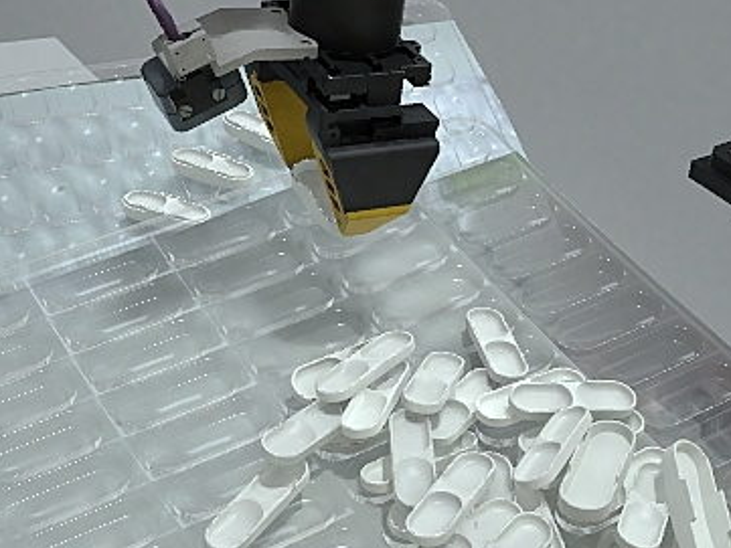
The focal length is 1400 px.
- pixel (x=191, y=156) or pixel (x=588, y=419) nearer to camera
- Of pixel (x=191, y=156) and pixel (x=588, y=419), the camera is closer to pixel (x=588, y=419).
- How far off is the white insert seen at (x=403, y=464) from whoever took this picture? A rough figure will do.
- The scene depth at the white insert seen at (x=403, y=464) is 65 centimeters.
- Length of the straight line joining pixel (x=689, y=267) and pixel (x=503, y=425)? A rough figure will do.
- Taking depth into account, pixel (x=689, y=267) and pixel (x=503, y=425) are 124 centimeters apart.
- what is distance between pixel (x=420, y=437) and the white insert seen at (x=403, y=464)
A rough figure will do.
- Measured point to point, pixel (x=420, y=437) and the white insert seen at (x=403, y=464) are 2 centimeters apart.
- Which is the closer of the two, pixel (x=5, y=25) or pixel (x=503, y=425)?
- In the comparison between pixel (x=5, y=25) and pixel (x=503, y=425), the closer to the camera is pixel (x=503, y=425).
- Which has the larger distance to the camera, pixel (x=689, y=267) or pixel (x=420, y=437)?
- Between pixel (x=689, y=267) and pixel (x=420, y=437), the object deeper in the scene is pixel (x=689, y=267).
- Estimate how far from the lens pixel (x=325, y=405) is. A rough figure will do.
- The image puts pixel (x=325, y=405) at a depth of 69 centimeters.
